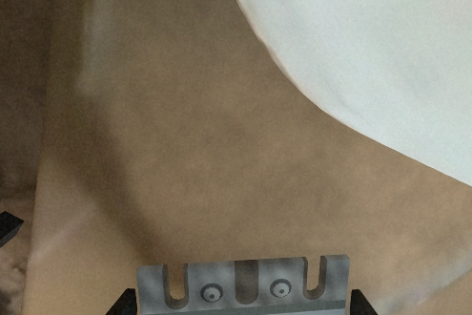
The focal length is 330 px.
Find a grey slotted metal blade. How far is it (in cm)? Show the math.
Position in the image: (237, 292)
Edge pixels: (139, 298), (347, 282)
Size in the image = √((347 - 139)² + (298 - 282)²) = 209 px
Actual size ≈ 8.5 cm
Distance = focal length · actual size / size in the image = 330 · 8.5 / 209 = 13.4 cm
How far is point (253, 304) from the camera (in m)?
0.135
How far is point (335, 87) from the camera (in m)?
0.070
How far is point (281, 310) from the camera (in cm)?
13.8
